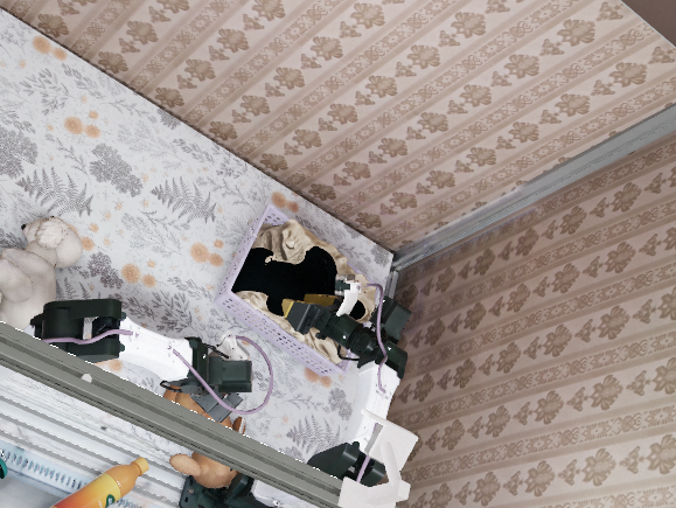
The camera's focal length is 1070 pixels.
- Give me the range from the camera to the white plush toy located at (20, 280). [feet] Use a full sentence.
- The white plush toy located at (20, 280) lies at roughly 6.3 feet from the camera.
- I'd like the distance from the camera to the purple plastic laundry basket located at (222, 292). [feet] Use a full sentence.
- The purple plastic laundry basket located at (222, 292) sits 7.5 feet from the camera.
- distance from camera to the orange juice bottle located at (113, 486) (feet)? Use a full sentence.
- The photo places the orange juice bottle located at (113, 486) at a depth of 6.5 feet.
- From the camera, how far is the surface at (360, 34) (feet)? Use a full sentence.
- The surface at (360, 34) appears at a camera distance of 6.8 feet.
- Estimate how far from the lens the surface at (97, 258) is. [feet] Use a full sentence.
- In camera coordinates, the surface at (97, 258) has a depth of 7.1 feet.
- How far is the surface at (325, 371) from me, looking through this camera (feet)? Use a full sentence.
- Measured from the camera, the surface at (325, 371) is 7.8 feet away.
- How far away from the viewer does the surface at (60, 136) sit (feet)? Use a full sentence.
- The surface at (60, 136) appears at a camera distance of 7.2 feet.
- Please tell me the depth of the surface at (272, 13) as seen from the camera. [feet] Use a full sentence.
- In this image, the depth of the surface at (272, 13) is roughly 6.8 feet.
